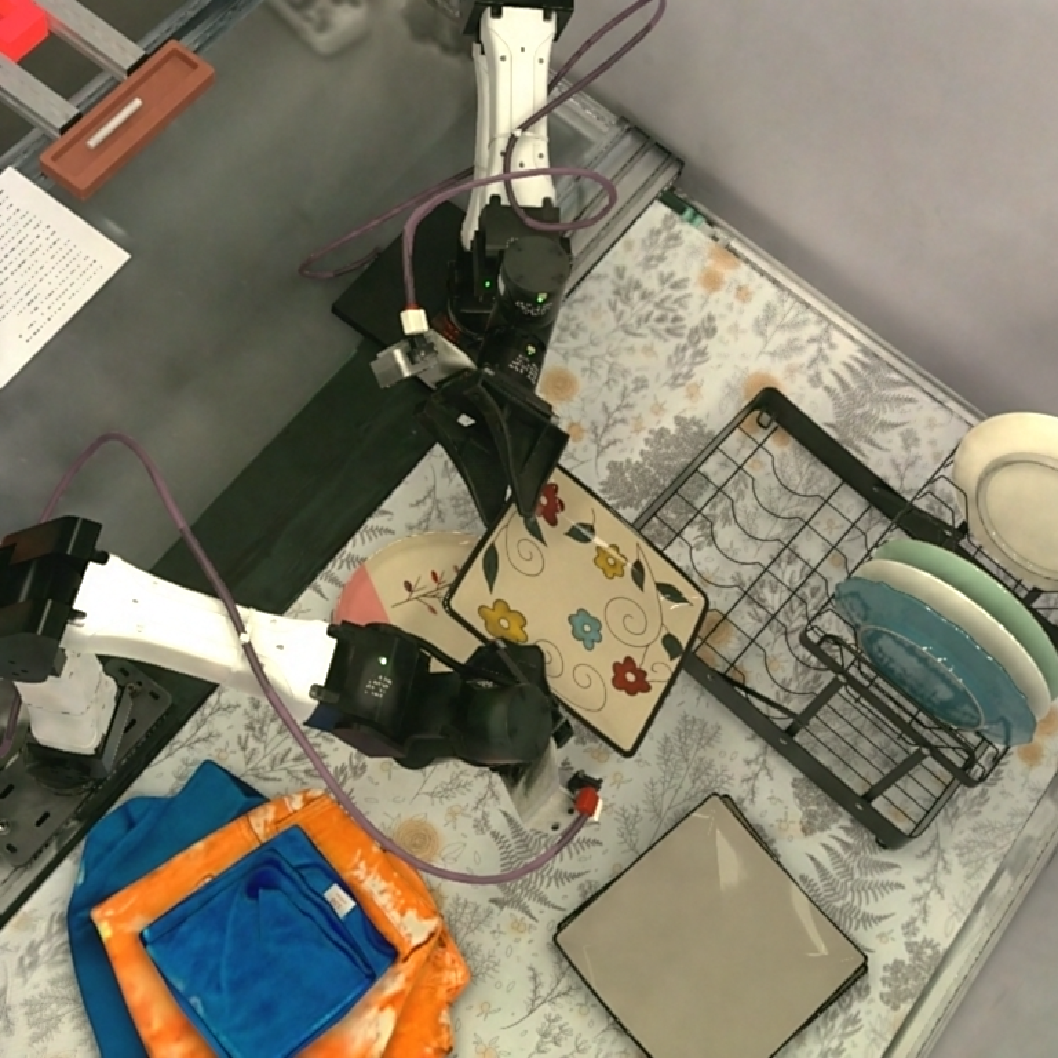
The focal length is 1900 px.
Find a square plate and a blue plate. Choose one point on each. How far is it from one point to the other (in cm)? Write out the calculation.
Square plate: at (756, 948), depth ≈ 177.2 cm
Blue plate: at (951, 657), depth ≈ 154.9 cm
Offset in the image plane ≈ 32.4 cm
Depth offset = 177.2 − 154.9 = 22.3 cm
Distance = √(offset in the image plane² + depth offset²) = √(32.4² + 22.3²) = 39.3 cm
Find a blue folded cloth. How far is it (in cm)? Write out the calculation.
Location: (278, 909)
Edge pixels: (186, 1016), (352, 892)
Apparent size = √((352 − 186)² + (1016 − 892)²) = 207 px
Real size ≈ 17.0 cm
Distance from the camera = focal length × real size / apparent size = 1900 × 17.0 / 207 = 156.0 cm
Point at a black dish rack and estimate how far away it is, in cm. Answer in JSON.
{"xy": [817, 444], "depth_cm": 196.5}
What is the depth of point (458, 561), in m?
1.83
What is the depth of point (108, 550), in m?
1.80
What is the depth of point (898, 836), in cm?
180.8
